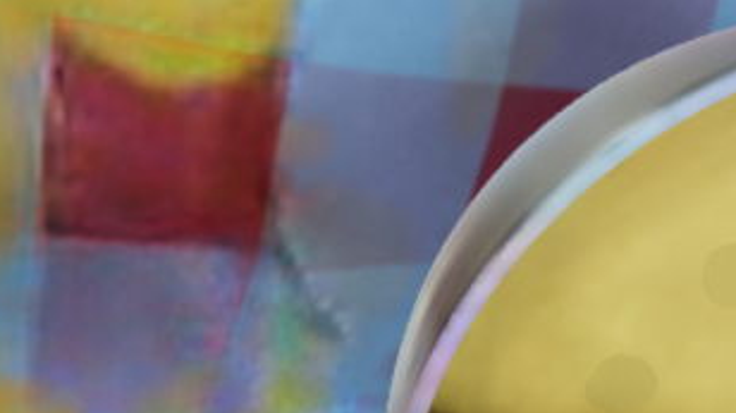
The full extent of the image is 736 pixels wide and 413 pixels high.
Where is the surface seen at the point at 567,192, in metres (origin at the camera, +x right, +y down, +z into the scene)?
(0.021, -0.002, 0.142)

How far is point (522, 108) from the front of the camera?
0.795 ft

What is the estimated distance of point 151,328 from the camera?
0.815 ft

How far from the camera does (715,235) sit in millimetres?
158

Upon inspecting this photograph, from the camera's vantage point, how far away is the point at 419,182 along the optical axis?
0.245 m

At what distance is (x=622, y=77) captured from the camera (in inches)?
6.24

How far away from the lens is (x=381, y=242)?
0.814ft

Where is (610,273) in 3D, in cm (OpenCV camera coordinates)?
(2.9, 0.8, 15.8)

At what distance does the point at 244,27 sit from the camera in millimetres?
231

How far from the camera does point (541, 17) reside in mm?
237

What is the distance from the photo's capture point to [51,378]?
0.819 ft
